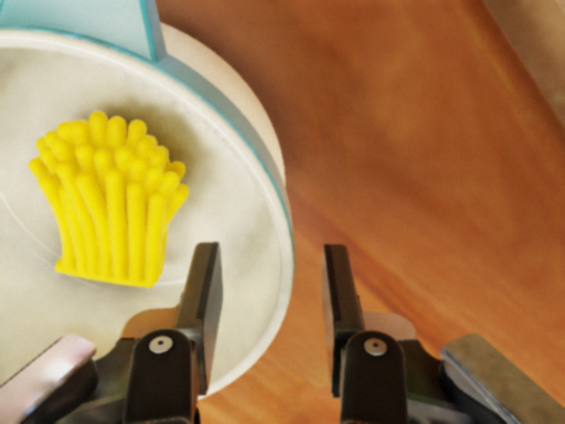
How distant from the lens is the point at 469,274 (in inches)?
8.20

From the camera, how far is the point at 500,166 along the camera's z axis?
0.600ft

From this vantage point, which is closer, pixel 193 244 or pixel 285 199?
pixel 285 199

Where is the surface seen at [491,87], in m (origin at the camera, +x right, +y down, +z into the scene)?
(0.072, -0.042, 0.168)

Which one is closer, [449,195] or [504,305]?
[449,195]

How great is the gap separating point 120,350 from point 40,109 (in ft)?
0.347

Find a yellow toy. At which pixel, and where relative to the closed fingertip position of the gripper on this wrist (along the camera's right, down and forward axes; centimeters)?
(89,175), offset (-5.9, -2.9, 1.2)

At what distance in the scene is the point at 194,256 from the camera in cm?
13.2

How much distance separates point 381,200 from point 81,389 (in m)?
0.131

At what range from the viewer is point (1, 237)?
0.632 ft

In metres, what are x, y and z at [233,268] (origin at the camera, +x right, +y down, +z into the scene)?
(-0.020, 0.023, 0.201)

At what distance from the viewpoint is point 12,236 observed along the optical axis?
0.642 feet

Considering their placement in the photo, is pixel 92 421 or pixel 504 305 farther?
pixel 504 305

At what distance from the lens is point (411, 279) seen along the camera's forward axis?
21.0cm

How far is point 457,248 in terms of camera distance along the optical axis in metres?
0.202

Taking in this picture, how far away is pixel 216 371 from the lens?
161 millimetres

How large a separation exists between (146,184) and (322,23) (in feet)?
0.255

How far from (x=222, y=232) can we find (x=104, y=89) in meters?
0.068
